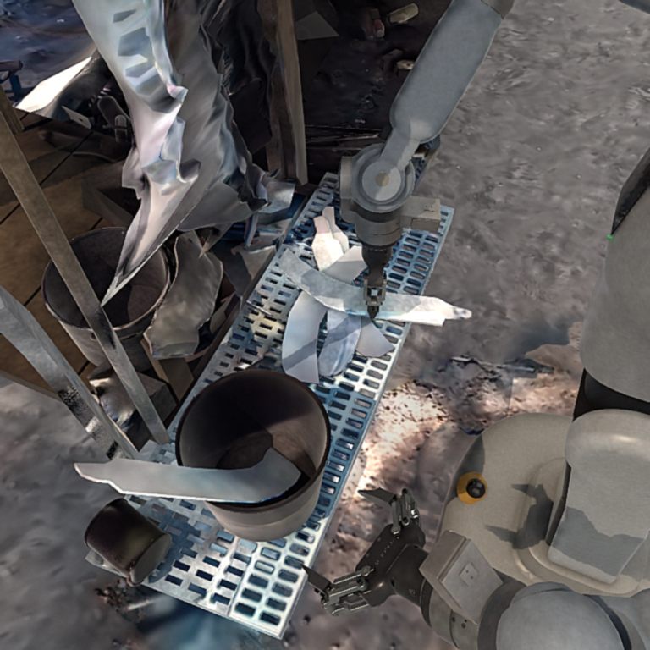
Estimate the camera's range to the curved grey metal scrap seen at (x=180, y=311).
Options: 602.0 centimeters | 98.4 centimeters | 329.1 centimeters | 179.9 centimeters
98.4 centimeters
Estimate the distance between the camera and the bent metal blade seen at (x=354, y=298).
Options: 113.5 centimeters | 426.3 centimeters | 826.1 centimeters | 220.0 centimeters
113.5 centimeters
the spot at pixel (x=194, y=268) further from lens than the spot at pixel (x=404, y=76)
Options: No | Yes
No
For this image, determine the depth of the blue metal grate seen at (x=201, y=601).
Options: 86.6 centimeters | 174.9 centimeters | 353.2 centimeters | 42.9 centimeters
86.6 centimeters
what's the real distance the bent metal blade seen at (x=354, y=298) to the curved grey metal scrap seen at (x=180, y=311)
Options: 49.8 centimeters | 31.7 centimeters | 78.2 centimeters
31.7 centimeters
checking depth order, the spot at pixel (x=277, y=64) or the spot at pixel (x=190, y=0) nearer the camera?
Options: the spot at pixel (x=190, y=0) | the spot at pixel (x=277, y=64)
the spot at pixel (x=190, y=0)
